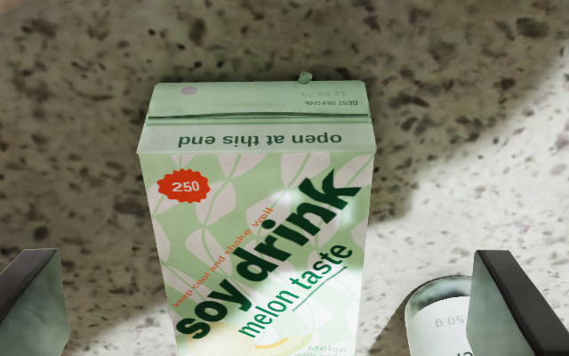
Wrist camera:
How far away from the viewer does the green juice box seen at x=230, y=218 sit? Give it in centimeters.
19.5 cm

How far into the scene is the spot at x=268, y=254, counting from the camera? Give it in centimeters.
20.5 cm

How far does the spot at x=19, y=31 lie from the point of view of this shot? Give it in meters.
0.196 m

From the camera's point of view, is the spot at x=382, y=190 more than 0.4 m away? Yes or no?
no

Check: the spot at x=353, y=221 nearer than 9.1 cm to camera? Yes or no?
no

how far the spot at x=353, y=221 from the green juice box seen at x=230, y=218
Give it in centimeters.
3.7 cm

